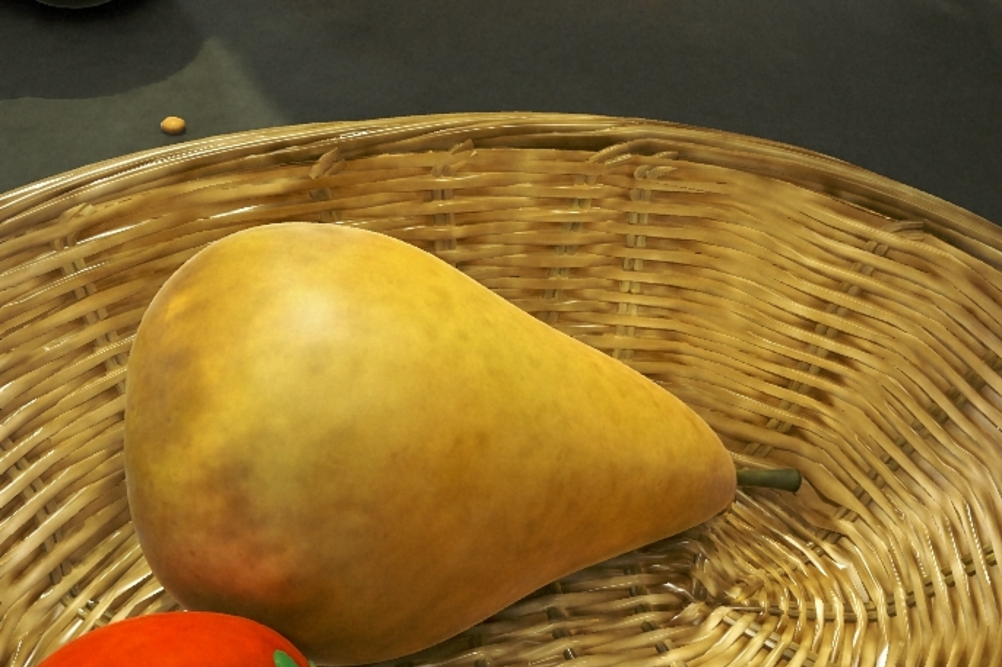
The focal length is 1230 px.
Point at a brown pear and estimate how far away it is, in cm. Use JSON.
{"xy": [437, 489], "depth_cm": 17.1}
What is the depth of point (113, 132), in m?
0.313
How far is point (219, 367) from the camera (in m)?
0.168
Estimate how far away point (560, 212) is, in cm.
23.5
